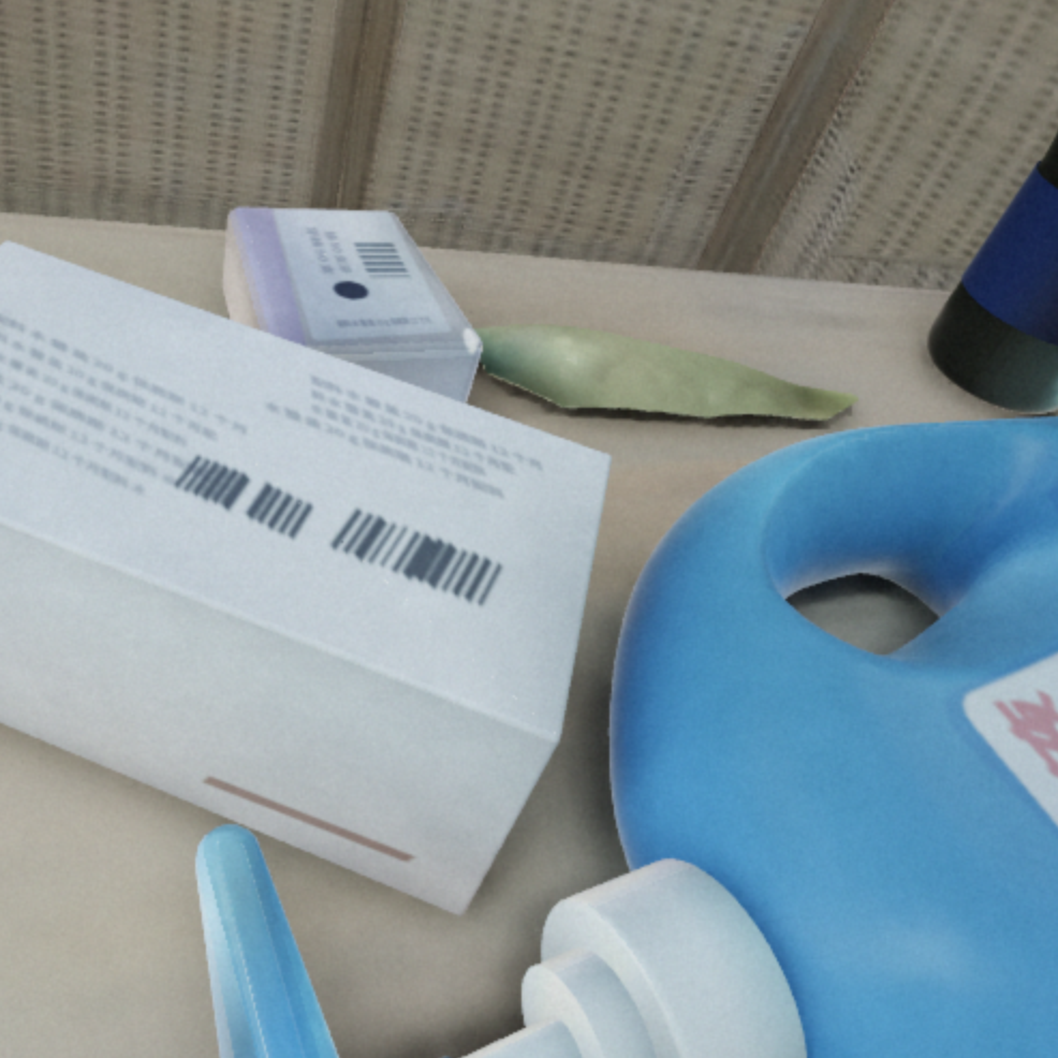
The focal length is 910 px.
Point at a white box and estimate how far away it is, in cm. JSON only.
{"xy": [393, 619], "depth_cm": 12.9}
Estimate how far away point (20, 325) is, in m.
0.16
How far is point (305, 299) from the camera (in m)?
0.23
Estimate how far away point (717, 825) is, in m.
0.13
